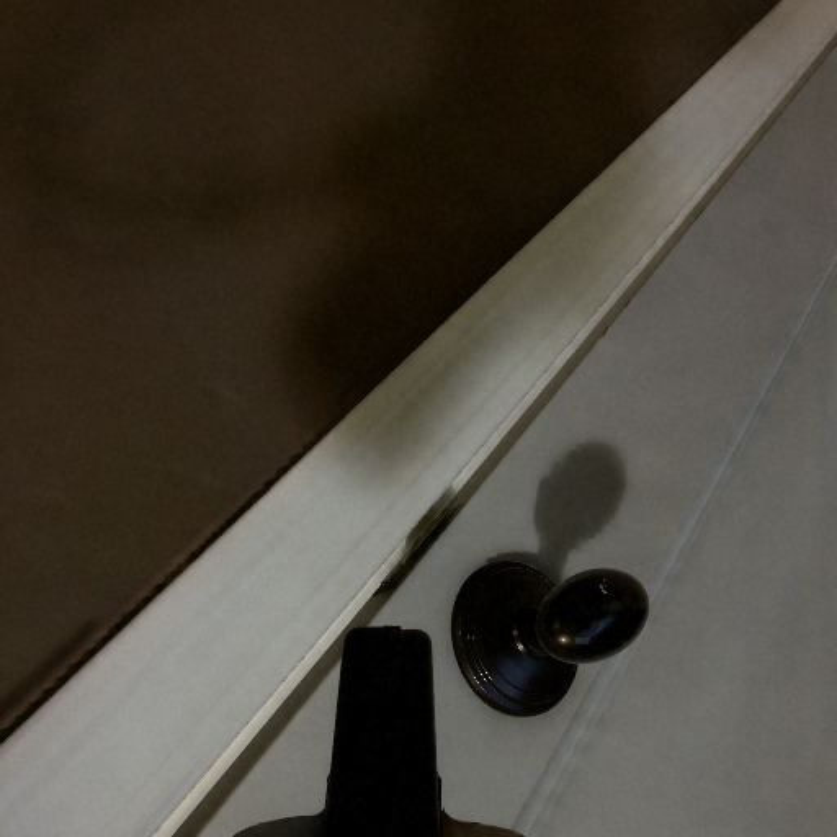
How far must I push the gripper forward so the fingertips line up with the point at (671, 662)? (Unit: meters) -> Approx. 0.236 m.
How far must I push the gripper forward so the fingertips line up with the point at (358, 221)? (Unit: meters) -> Approx. 0.334 m.
How far must I push the gripper forward so the fingertips line up with the point at (183, 200)? (Unit: meters) -> Approx. 0.290 m.
